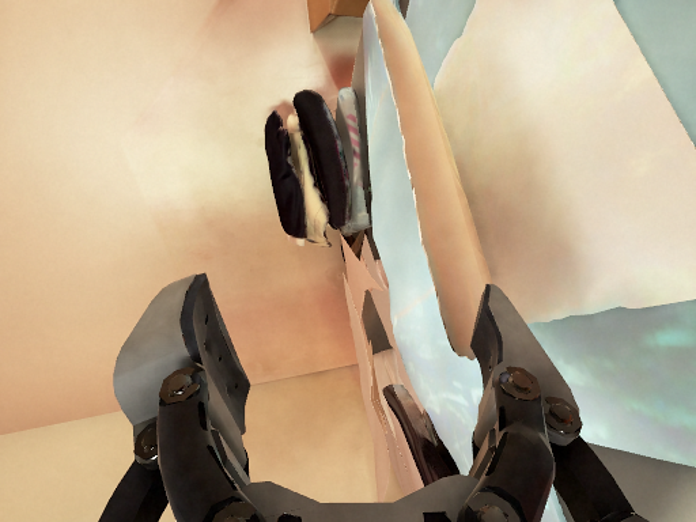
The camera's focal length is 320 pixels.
How much lateral travel brings the tool tip in line with the dark bag at x=419, y=432? A rough figure will do.
right by 9 cm
How far is it, along the gripper's heading, from the fingertips to the flat tan sheet at x=411, y=462? A rough figure will do.
approx. 5 cm
At what distance from the camera does the black folded garment at x=336, y=200 appear? A rough figure will do.
approx. 54 cm
Which direction and how far sideways to align the fingertips with the flat tan sheet at x=411, y=462? A rough figure will do.
right by 8 cm
